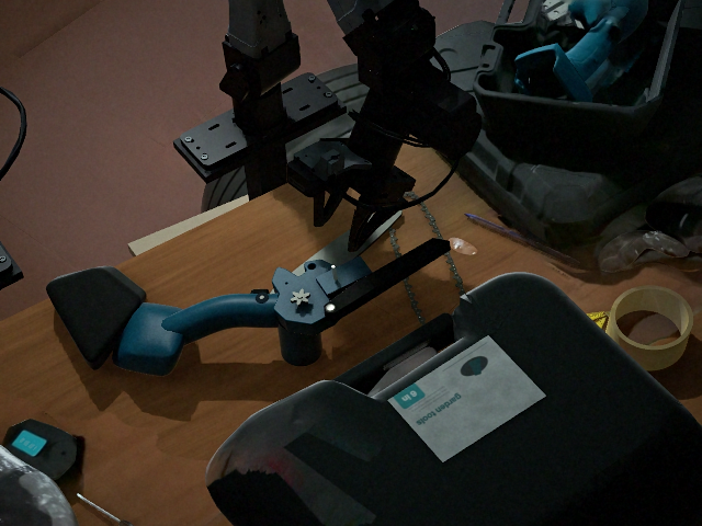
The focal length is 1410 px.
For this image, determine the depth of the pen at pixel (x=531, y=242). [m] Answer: 1.62
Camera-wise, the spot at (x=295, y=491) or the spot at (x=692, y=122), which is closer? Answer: spot at (x=295, y=491)
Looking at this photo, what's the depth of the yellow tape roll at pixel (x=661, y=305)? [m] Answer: 1.53
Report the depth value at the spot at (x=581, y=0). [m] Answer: 1.71
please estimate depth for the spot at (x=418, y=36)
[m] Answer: 1.45
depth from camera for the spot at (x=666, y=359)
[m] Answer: 1.49
